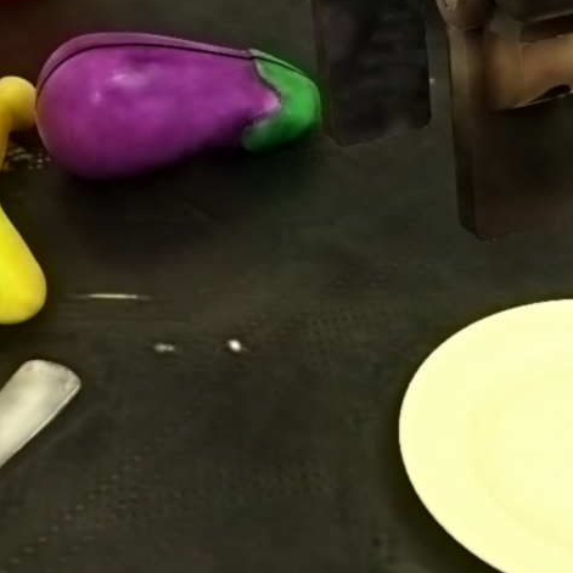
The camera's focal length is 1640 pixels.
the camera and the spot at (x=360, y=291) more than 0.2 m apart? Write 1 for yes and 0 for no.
1
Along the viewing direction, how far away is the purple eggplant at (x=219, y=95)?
0.430 m
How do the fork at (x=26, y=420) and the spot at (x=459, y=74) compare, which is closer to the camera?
The spot at (x=459, y=74)
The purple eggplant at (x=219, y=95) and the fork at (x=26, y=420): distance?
0.108 m
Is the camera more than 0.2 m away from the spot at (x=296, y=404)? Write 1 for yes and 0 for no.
1
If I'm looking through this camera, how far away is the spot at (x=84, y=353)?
0.388 m
